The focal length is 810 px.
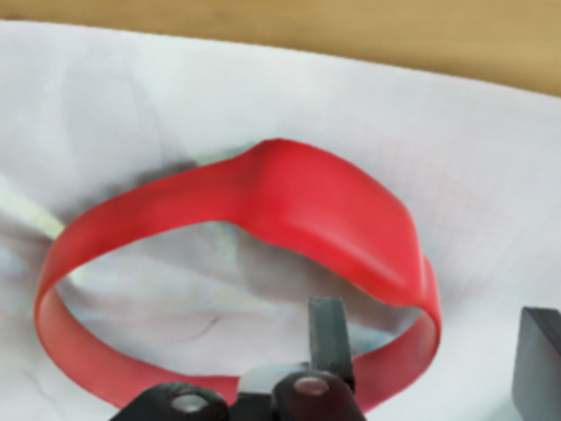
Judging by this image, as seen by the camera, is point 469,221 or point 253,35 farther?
point 469,221

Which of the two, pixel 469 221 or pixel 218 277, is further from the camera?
pixel 218 277

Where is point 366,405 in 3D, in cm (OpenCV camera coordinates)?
(2.0, 4.6, 19.3)

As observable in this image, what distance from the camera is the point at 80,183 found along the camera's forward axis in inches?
6.30

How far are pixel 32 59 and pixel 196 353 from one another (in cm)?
9.4

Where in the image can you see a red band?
[352,243]

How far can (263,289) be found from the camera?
18.5cm

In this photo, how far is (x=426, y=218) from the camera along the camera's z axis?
0.163 m

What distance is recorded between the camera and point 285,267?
0.178m

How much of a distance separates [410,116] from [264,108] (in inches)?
1.00

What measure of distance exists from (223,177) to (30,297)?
69 millimetres

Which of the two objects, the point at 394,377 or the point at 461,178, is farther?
the point at 394,377

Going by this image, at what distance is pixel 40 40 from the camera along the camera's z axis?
0.135 meters

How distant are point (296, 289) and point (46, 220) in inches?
2.25

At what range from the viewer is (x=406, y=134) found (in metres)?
0.143

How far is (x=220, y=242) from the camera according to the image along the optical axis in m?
0.174

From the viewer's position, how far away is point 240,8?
132 millimetres

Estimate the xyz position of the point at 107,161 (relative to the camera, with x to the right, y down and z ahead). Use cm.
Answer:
(-3.4, -1.0, 15.6)
